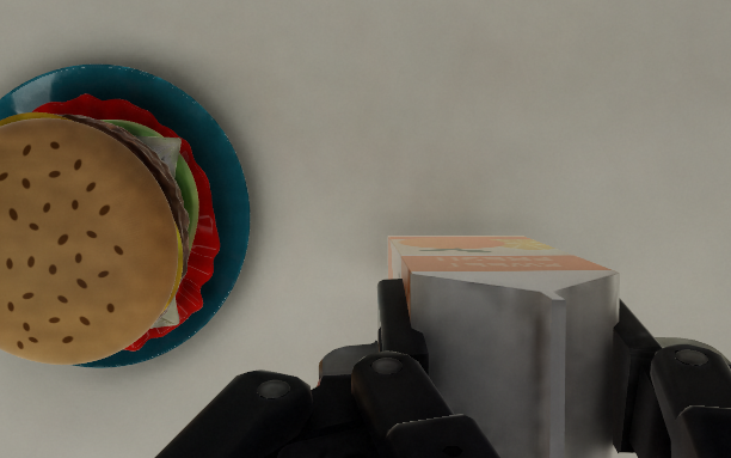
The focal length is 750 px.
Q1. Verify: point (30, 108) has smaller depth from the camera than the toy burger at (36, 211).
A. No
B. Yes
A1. A.

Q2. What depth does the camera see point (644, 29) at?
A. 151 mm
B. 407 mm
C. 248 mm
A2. C.

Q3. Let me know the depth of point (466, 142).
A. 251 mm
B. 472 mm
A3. A.

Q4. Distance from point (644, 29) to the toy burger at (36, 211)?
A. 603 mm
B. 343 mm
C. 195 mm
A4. C.

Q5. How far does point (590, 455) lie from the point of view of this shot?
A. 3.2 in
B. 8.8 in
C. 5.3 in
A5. C.

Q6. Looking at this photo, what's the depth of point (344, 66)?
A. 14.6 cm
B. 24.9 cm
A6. B.

